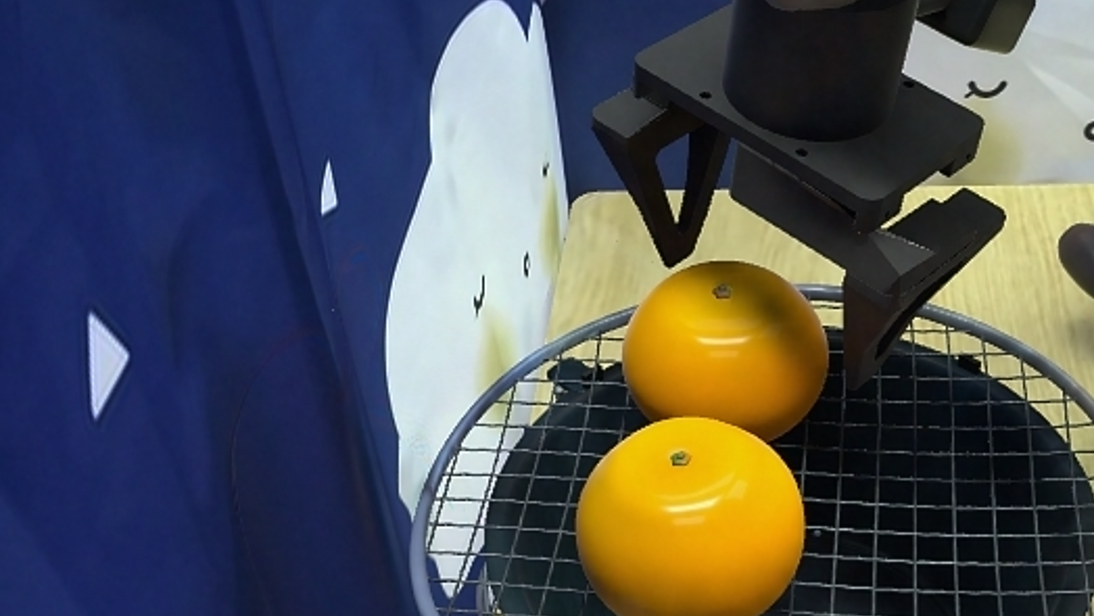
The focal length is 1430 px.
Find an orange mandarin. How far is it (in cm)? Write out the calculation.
Position in the image: (685, 493)
Opposite edges: (576, 528), (803, 528)
Size in pixels = 803 - 576 = 227 px
Real size ~ 7.3 cm
Depth = focal length * real size / size in pixels = 1430 * 7.3 / 227 = 46.0 cm
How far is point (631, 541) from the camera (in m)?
0.444
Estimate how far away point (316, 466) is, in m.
0.547
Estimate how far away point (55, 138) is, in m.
0.329
